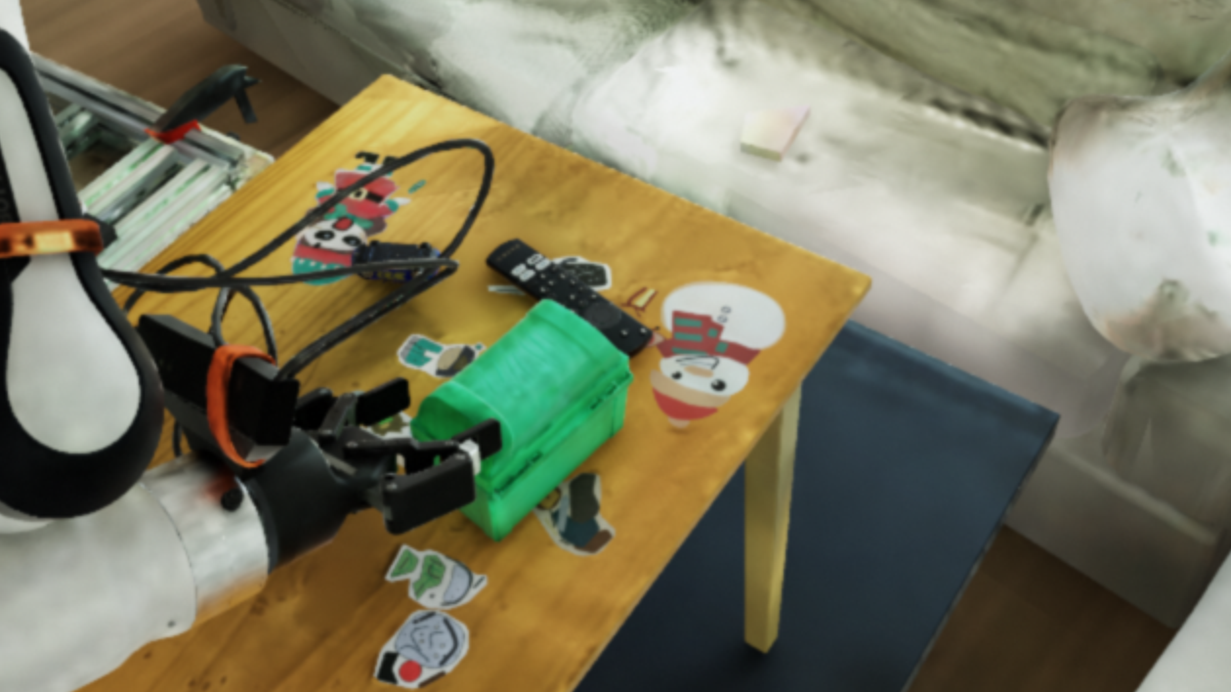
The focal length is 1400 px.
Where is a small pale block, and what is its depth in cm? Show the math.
Position in the image: (764, 141)
Edges: (740, 133), (798, 133)
Size in the image = 798 - 740 = 58 px
Physical size ≈ 8.2 cm
Distance from the camera = focal length × physical size / size in the image = 1400 × 8.2 / 58 = 197.9 cm
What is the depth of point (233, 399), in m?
0.75
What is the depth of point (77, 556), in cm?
70.2
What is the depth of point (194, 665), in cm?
88.2
